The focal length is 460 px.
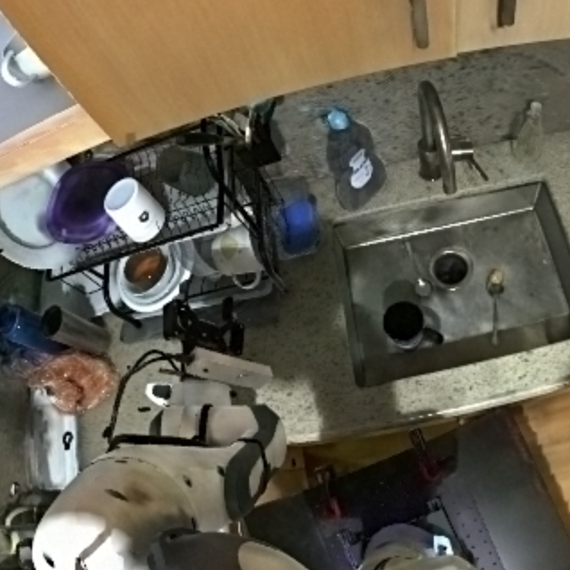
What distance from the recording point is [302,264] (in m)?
1.047

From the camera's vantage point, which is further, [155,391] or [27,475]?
[27,475]

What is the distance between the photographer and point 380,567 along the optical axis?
523mm

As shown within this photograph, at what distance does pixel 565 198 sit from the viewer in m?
0.890

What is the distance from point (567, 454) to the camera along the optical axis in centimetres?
139.7

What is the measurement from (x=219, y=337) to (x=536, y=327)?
72.9 cm

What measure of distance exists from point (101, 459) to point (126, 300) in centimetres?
76.0

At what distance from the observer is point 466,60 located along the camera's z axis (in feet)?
2.472

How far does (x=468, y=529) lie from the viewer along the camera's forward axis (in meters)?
0.738

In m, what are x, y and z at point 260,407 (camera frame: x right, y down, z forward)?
(-0.034, 0.157, 0.577)

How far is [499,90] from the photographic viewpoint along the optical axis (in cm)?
82.7

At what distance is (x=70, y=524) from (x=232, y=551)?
0.353 feet

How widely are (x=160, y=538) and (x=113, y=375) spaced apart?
3.118ft

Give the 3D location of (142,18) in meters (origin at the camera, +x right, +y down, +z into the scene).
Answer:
(-0.141, -0.235, 0.358)

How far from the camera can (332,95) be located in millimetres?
848

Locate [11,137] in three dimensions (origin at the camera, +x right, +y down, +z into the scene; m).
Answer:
(-0.363, -0.179, 0.505)

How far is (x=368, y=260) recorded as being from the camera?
116.2 cm

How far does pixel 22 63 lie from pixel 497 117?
36.76 inches

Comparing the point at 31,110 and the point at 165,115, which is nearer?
the point at 165,115

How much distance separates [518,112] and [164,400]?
93.2cm

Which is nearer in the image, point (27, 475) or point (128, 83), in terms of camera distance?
point (128, 83)

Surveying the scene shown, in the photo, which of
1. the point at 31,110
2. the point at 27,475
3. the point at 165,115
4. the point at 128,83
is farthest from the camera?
the point at 27,475

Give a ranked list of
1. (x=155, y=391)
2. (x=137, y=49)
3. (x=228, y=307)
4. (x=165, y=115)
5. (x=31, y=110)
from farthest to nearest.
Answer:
(x=228, y=307) > (x=155, y=391) > (x=31, y=110) > (x=165, y=115) > (x=137, y=49)
